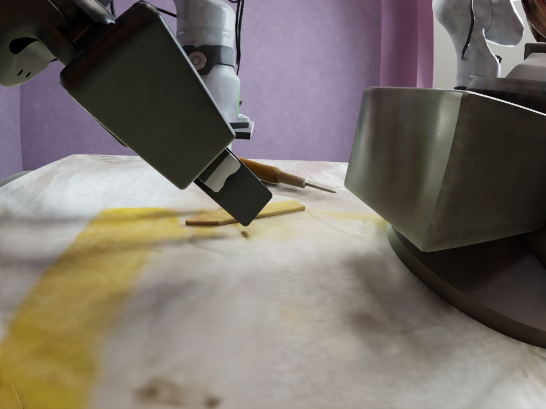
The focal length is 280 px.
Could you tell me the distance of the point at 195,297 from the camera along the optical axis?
0.309 feet

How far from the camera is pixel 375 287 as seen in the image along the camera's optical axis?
4.16 inches

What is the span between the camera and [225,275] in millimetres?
109

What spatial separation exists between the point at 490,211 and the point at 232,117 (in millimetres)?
471

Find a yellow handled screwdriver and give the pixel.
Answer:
(267,172)

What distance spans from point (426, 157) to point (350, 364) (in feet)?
0.206

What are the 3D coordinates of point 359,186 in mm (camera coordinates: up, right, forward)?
(7, 34, 108)

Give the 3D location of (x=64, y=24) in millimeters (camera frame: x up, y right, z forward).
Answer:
(55, -64, 58)

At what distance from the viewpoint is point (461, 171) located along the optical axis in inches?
2.46

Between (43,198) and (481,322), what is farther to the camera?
(43,198)

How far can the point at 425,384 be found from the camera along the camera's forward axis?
0.199ft

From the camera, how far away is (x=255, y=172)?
228 mm

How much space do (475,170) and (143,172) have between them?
0.246 metres

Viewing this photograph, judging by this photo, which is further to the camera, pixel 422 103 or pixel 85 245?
pixel 85 245

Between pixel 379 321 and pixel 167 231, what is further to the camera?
pixel 167 231

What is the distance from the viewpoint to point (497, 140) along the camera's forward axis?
6.2 centimetres

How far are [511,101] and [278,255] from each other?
14.0cm

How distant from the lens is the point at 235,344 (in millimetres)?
76
